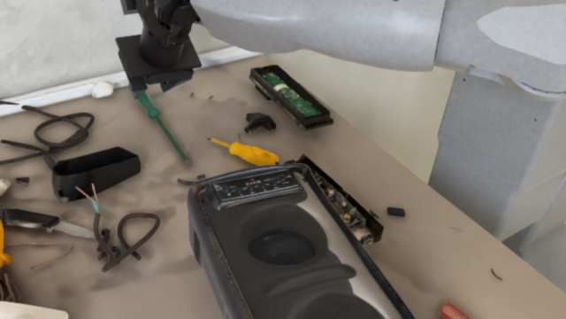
distance the small knife @ (32,219) and the green screwdriver @ (153,115)
(a) 27 cm
(b) 14 cm
a
What's the camera depth reading for the small knife @ (32,219)?
(a) 147 cm
(b) 72 cm
b
Which object has the greater depth, the green screwdriver @ (153,115) or the spot at pixel (529,233)?
(a) the green screwdriver @ (153,115)
(b) the spot at pixel (529,233)
b
what depth is the spot at pixel (449,74) at
(a) 20 cm
(b) 83 cm
(c) 169 cm
(d) 41 cm
c
In terms of depth, which comes first from the camera: the black speaker box @ (259,177) or the black plastic casing @ (112,167)?
(a) the black plastic casing
(b) the black speaker box
b
Q: distance between the black plastic casing @ (112,167) and the black speaker box @ (259,177)?
(a) 25 cm
(b) 37 cm
a
Distance, the black connector @ (251,119) to the white cable trunking strip @ (84,89)?
(a) 116 cm
(b) 57 cm
(c) 28 cm
c
